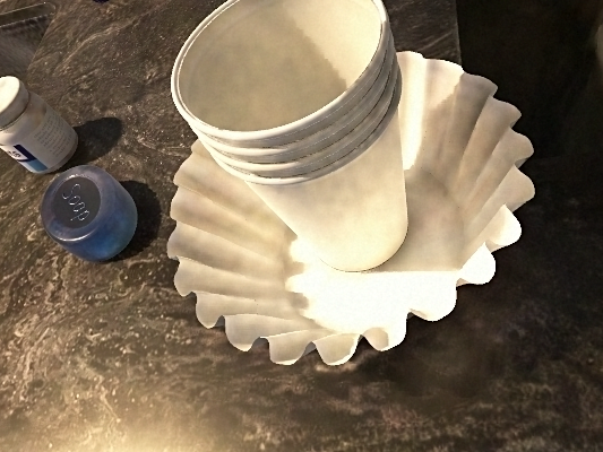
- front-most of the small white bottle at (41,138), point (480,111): point (480,111)
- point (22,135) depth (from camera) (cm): 40.0
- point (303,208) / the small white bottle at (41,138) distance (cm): 27.4
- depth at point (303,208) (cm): 22.8
